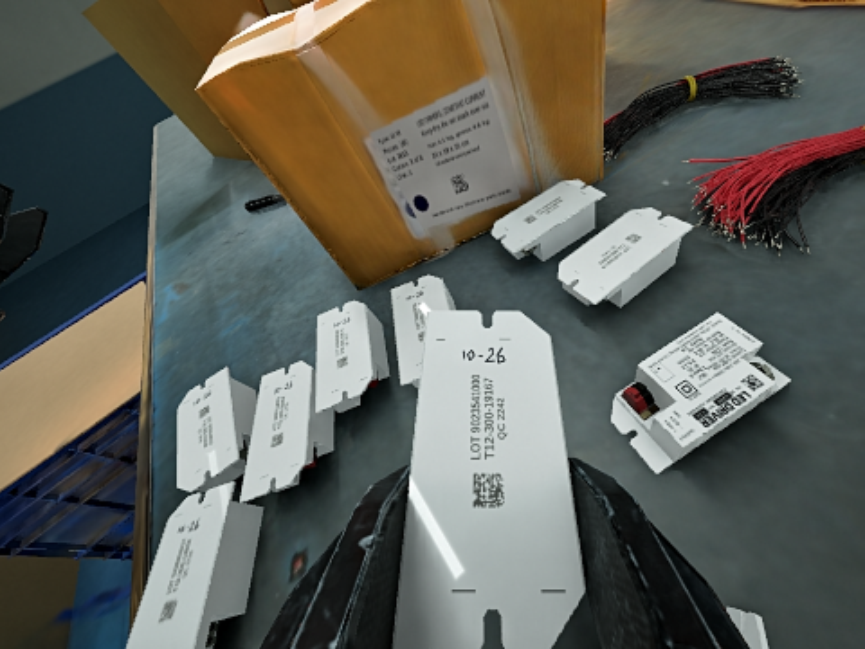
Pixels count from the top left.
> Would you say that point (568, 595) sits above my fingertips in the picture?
No.
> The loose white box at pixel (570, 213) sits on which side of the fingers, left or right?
right
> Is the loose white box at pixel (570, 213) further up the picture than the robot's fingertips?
Yes.
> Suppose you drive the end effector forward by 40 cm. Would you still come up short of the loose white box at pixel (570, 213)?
No.
